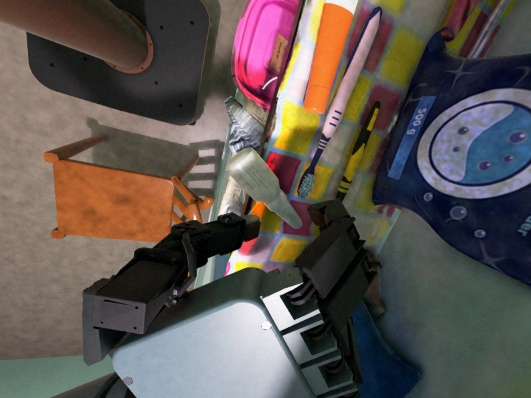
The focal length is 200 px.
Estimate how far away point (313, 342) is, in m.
0.117
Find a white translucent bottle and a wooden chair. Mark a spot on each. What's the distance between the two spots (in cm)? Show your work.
White translucent bottle: at (259, 188), depth ~ 19.2 cm
Wooden chair: at (92, 191), depth ~ 79.5 cm
Gap across the image ~ 74.4 cm
Depth gap = 79.5 - 19.2 = 60.3 cm
Total distance = sqrt(gap across the image**2 + depth gap**2) = sqrt(74.4**2 + 60.3**2) = 95.8 cm
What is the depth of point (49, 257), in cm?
120.4
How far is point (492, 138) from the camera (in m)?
0.156
